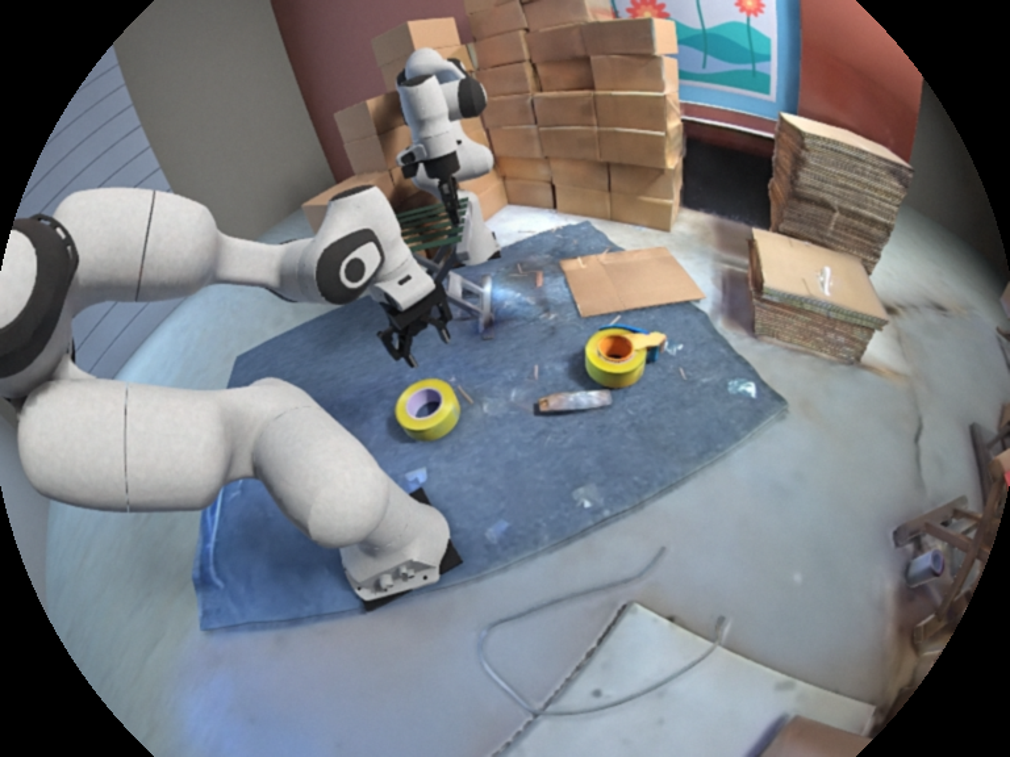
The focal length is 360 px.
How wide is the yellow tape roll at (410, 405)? ~5.1 inches.
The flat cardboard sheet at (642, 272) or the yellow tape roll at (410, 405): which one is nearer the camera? The yellow tape roll.
